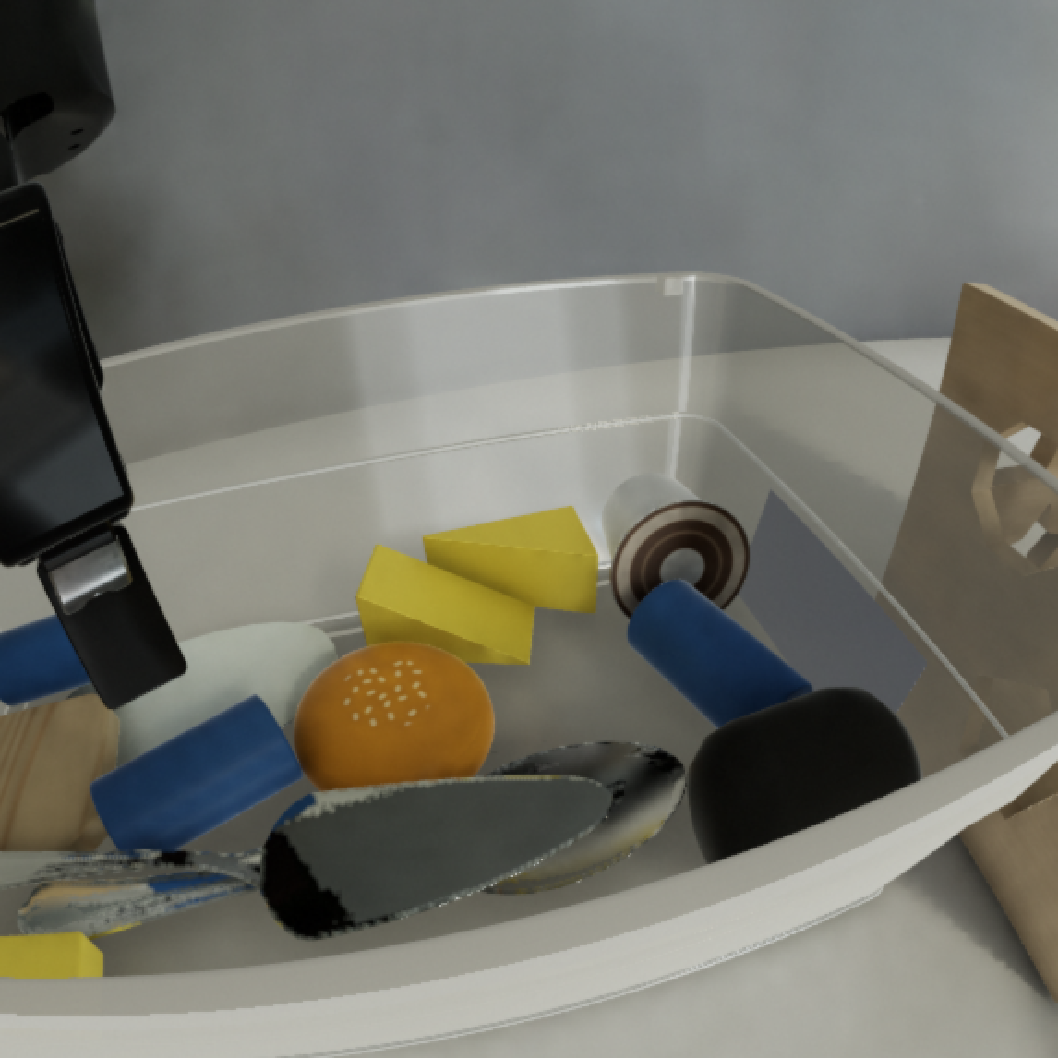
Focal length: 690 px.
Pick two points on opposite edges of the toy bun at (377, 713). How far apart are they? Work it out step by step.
Real span: about 6.0 cm
Opposite edges: (294, 722), (491, 703)
Span in the image = sqrt((491 - 294)^2 + (722 - 703)^2) = 198 px
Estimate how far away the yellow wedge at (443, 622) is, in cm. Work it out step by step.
Real span: about 6.2 cm
Opposite edges: (358, 588), (529, 657)
Span in the image = sqrt((529 - 358)^2 + (657 - 588)^2) = 184 px
Depth = focal length * real span / span in the image = 690 * 6.2 / 184 = 23.2 cm
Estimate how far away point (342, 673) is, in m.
0.209
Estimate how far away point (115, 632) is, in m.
0.134
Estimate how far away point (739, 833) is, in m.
0.139
